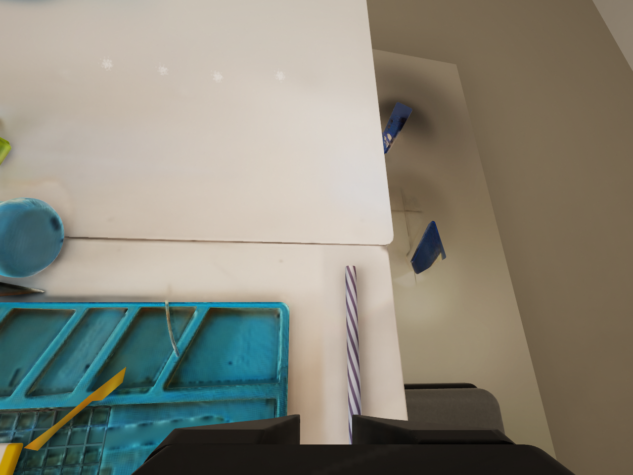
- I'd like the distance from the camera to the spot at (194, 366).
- 6.3 inches
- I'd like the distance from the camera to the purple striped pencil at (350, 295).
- 7.3 inches
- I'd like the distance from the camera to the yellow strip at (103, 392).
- 5.6 inches
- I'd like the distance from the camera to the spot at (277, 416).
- 6.1 inches
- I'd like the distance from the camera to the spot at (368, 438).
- 3.4 inches
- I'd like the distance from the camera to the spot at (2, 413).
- 5.4 inches
